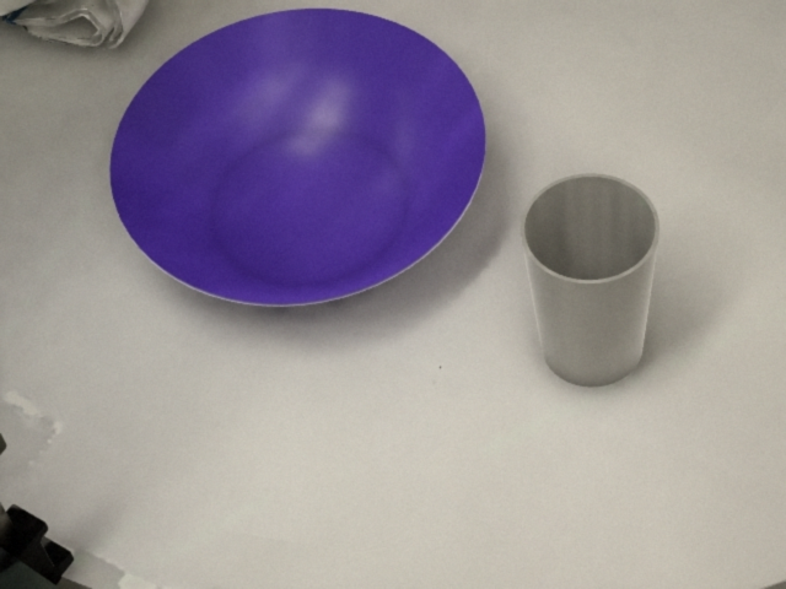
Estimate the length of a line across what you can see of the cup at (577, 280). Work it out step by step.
Physical span ≈ 5.9 cm
Opposite edges: (529, 280), (652, 280)
Span in pixels = 652 − 529 = 123 px
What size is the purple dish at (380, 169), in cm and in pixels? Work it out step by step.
Physical span ≈ 20.1 cm
Opposite edges: (111, 194), (483, 120)
Span in pixels = √((483 − 111)² + (194 − 120)²) = 379 px
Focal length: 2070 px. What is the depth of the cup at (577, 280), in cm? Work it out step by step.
Distance from the camera = focal length × physical span ÷ span in pixels = 2070 × 5.9 ÷ 123 = 99.3 cm
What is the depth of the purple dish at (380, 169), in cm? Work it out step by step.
Distance from the camera = focal length × physical span ÷ span in pixels = 2070 × 20.1 ÷ 379 = 109.8 cm
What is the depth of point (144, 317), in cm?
110.5
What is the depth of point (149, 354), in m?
1.09
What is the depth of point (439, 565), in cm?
100.3
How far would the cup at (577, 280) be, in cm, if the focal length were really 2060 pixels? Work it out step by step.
Distance from the camera = focal length × physical span ÷ span in pixels = 2060 × 5.9 ÷ 123 = 98.8 cm
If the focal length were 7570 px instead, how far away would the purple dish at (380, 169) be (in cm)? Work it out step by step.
Distance from the camera = focal length × physical span ÷ span in pixels = 7570 × 20.1 ÷ 379 = 401.5 cm
